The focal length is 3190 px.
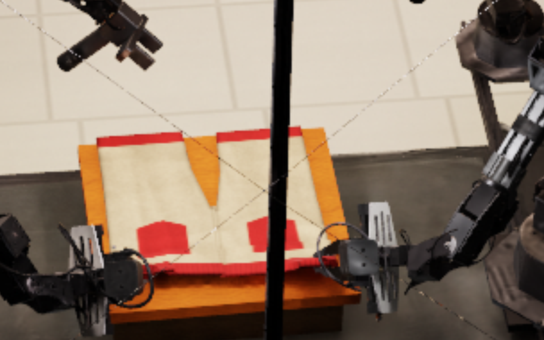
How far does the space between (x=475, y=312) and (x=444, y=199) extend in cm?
23.7

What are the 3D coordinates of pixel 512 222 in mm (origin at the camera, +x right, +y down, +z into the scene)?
(349, 76, 4622)

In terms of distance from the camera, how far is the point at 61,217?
463.7 cm

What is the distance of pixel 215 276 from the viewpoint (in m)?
4.419

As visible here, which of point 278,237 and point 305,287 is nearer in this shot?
point 278,237

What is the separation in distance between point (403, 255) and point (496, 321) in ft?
0.984

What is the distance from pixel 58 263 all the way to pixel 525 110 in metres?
0.757

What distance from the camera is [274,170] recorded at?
12.231 ft

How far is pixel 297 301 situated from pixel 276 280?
541 mm

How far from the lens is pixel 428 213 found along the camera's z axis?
4.659m

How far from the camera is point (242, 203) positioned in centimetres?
452.5

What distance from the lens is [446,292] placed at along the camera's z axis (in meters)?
4.538

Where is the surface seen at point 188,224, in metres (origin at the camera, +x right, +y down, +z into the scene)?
(-0.117, 0.077, 4.489)

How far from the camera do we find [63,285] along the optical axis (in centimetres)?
421.8

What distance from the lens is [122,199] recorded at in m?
4.525

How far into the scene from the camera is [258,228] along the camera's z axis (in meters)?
4.484

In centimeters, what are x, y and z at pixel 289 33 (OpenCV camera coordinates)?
(1.9, -15.4, 359.0)

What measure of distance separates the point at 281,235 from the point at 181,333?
66.8cm

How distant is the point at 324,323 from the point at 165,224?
0.865 feet
